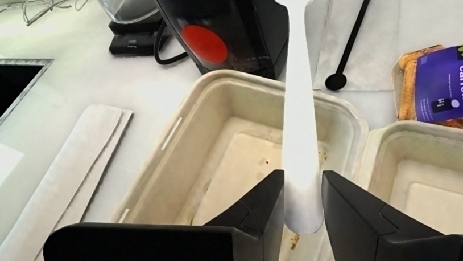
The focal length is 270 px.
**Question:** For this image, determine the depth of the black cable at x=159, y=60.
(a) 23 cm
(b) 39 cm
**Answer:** b

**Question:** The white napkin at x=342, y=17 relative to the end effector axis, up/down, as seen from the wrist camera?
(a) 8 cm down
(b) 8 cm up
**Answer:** b

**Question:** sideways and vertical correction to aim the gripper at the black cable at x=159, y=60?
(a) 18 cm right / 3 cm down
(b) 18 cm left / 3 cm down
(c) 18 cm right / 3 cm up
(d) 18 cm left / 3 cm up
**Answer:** d

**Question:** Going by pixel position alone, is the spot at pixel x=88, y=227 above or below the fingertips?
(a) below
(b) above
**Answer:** a

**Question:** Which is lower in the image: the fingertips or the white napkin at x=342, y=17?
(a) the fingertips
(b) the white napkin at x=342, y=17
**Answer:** a

